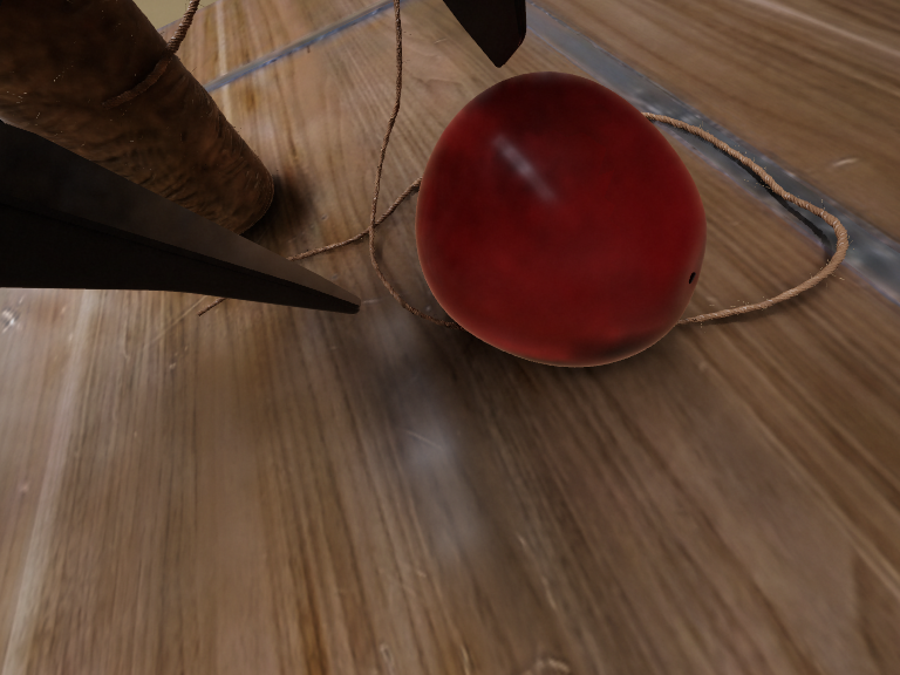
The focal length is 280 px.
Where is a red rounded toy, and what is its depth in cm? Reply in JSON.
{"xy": [510, 243], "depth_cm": 6.5}
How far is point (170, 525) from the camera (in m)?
0.113
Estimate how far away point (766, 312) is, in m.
0.103
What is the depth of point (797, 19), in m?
0.156
